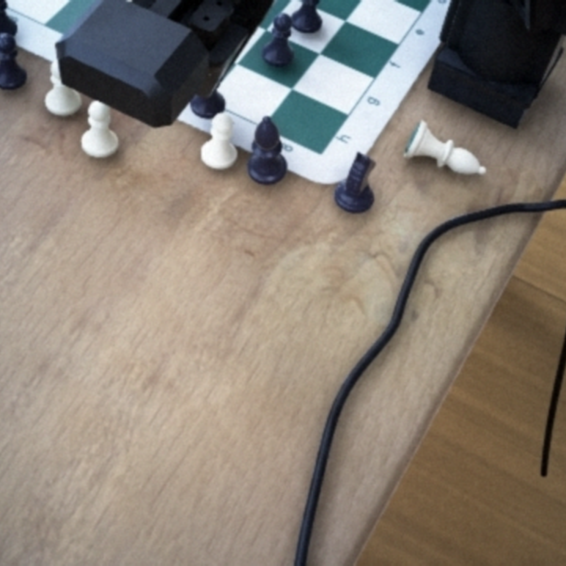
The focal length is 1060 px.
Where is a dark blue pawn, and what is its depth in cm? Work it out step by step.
Position in the image: (275, 52)
Edge pixels: (277, 14), (277, 67)
Apparent span = 67 - 14 = 53 px
Real span ≈ 3.3 cm
Distance from the camera = focal length * real span / apparent span = 1060 * 3.3 / 53 = 66.0 cm
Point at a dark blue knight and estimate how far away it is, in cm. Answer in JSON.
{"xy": [351, 192], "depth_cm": 58.3}
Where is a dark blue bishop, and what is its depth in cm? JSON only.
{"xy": [275, 165], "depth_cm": 59.1}
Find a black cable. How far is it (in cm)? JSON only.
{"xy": [558, 379], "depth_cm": 75.0}
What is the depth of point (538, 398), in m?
1.433
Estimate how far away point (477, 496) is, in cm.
133.5
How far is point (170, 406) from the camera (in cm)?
50.8
